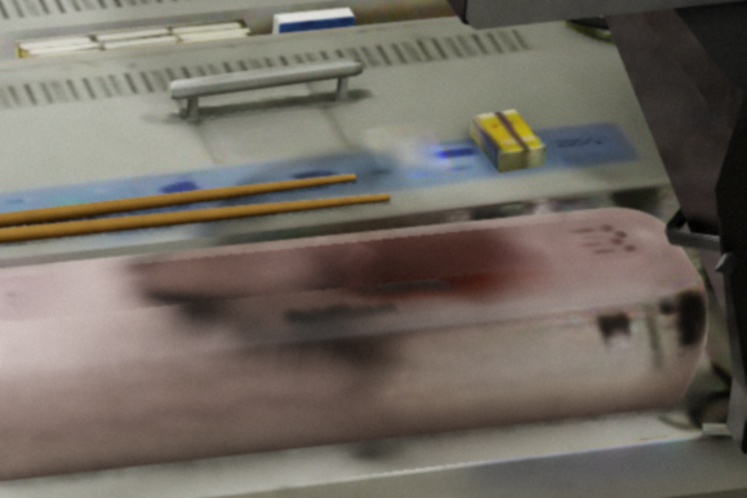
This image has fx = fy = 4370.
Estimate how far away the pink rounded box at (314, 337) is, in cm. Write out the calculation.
Real size ≈ 9.1 cm
Endpoints: (303, 237), (326, 444)
Size in the image = √((326 − 303)² + (444 − 237)²) = 208 px
Depth = focal length × real size ÷ size in the image = 4370 × 9.1 ÷ 208 = 191.2 cm
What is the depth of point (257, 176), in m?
1.962
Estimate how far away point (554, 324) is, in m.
1.870
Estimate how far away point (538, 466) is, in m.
1.875
